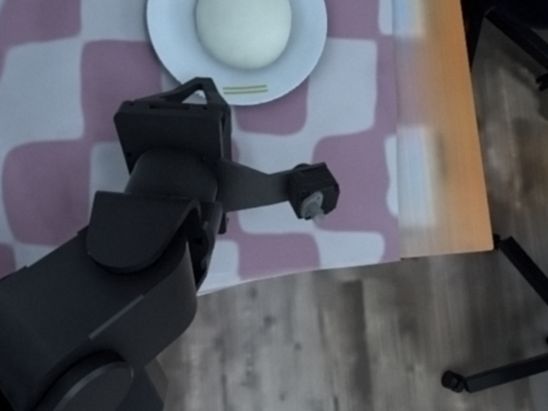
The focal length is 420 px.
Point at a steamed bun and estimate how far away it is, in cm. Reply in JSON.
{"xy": [230, 15], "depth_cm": 34.5}
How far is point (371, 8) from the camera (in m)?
0.398
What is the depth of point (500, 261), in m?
1.198
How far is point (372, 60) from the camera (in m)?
0.394
